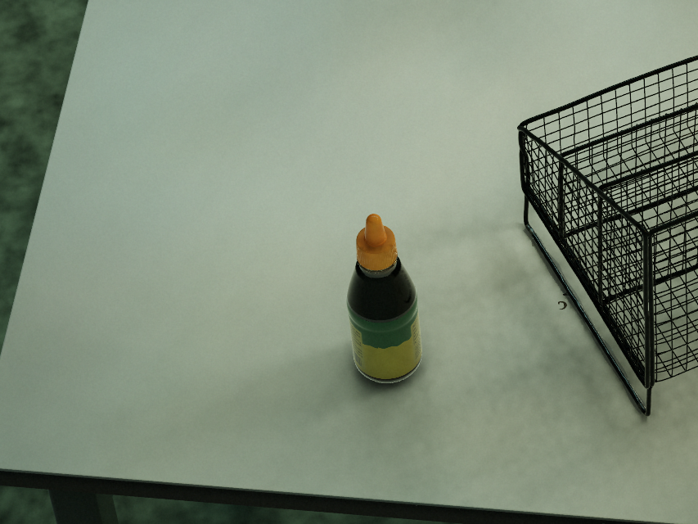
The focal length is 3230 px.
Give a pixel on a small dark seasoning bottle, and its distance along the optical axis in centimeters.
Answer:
(394, 350), 253.9 centimeters

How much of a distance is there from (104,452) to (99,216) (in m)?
0.24

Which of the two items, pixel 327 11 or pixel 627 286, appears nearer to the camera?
pixel 627 286

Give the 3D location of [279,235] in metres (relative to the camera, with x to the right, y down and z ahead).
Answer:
(-0.058, -0.022, 2.681)

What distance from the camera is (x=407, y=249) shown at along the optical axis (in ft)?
8.73

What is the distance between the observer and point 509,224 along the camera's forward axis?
2670 millimetres

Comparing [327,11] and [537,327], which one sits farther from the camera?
[327,11]

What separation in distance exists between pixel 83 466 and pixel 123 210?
0.26 metres

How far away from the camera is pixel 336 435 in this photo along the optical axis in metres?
2.55

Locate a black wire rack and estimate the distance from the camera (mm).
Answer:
(572,259), 2581 mm

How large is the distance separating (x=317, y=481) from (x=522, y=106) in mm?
416

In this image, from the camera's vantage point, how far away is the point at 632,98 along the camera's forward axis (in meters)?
2.75

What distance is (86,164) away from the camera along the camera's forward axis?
108.08 inches

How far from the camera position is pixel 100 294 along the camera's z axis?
8.716ft

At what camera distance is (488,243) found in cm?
265.9

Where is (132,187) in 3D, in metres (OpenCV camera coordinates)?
(-0.183, -0.063, 2.726)

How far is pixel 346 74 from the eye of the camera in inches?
109.76

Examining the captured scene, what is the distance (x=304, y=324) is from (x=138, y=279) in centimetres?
14.8
